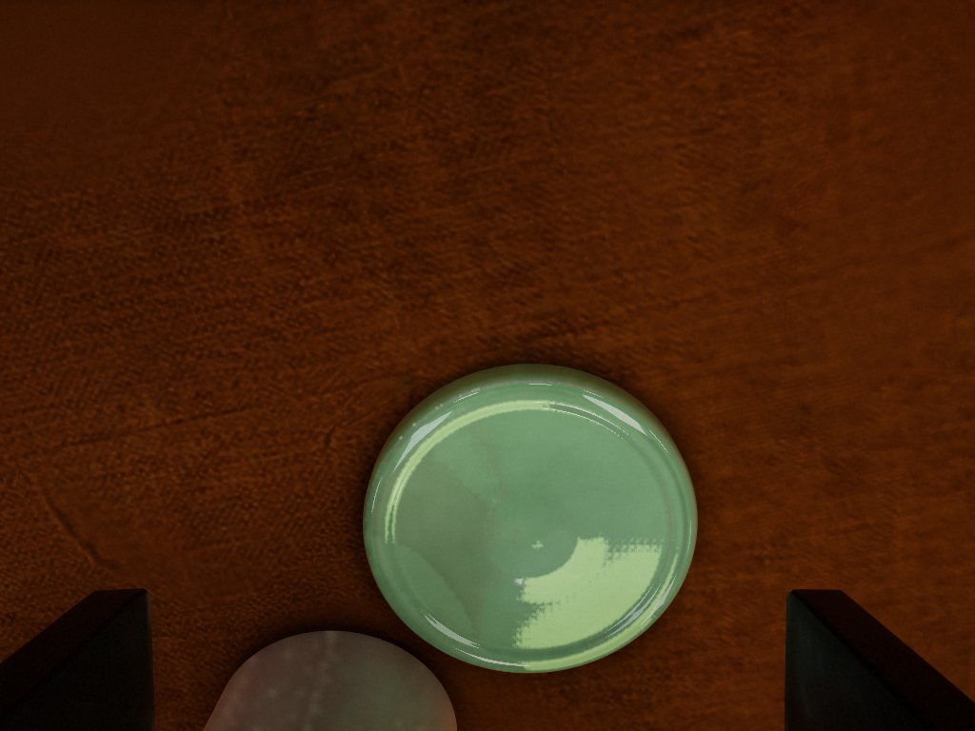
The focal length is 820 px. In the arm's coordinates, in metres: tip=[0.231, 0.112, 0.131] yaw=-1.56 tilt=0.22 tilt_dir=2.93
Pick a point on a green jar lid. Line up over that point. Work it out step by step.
Green jar lid: pixel (521, 529)
Spot straight below the gripper: (491, 433)
Gap right in the image ≈ 0.008 m
Gap up in the image ≈ -0.026 m
Image right, in the arm's axes = (cos(yaw), sin(yaw)) = (cos(-1.56), sin(-1.56)) = (0.011, -1.000)
Image up, in the arm's axes = (-sin(yaw), cos(yaw)) = (1.000, 0.011)
Move = gap right · image right + gap up · image up = 0.008 · (0.011, -1.000) + (-0.026) · (1.000, 0.011) = (-0.026, -0.008) m
Goal = tip + move = (0.231, 0.112) + (-0.026, -0.008) = (0.205, 0.104) m
Length of the move = √((-0.026)² + (-0.008)²) = 0.027 m
Lined up before moving (within 0.02 m)? 0.027 ≥ 0.02, so no
